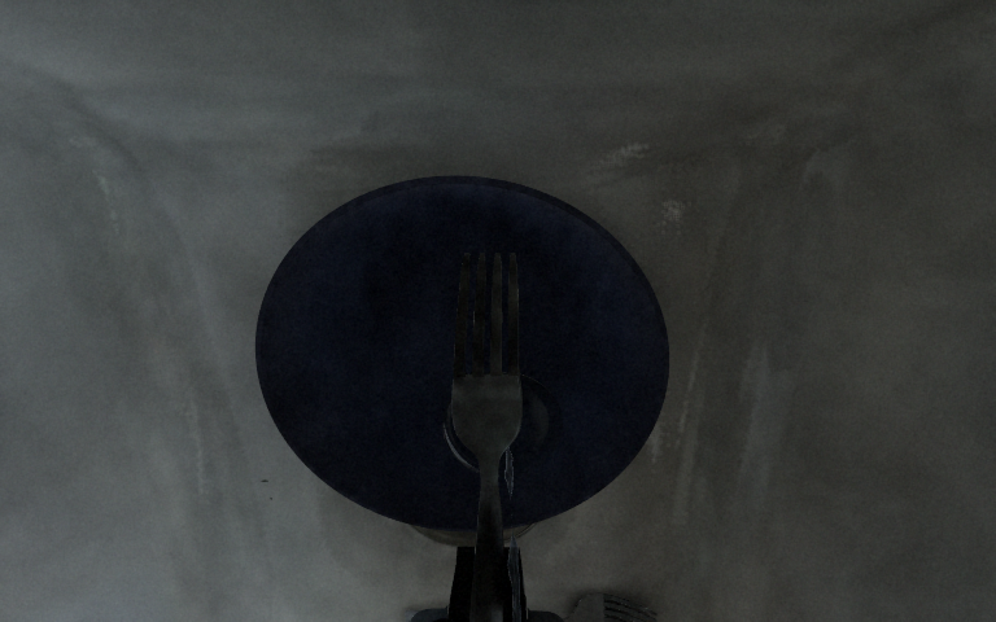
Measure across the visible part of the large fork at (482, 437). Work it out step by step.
Real span: about 2.1 cm
Edges: (458, 437), (515, 437)
Span in the image = 515 - 458 = 57 px
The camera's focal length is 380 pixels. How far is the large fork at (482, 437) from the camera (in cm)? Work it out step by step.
Distance from the camera = focal length * real span / span in the image = 380 * 2.1 / 57 = 14.0 cm
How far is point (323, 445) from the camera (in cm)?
18.4
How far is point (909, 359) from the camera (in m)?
0.15
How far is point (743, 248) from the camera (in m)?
0.20
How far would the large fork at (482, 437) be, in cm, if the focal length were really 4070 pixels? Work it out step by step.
Distance from the camera = focal length * real span / span in the image = 4070 * 2.1 / 57 = 149.9 cm
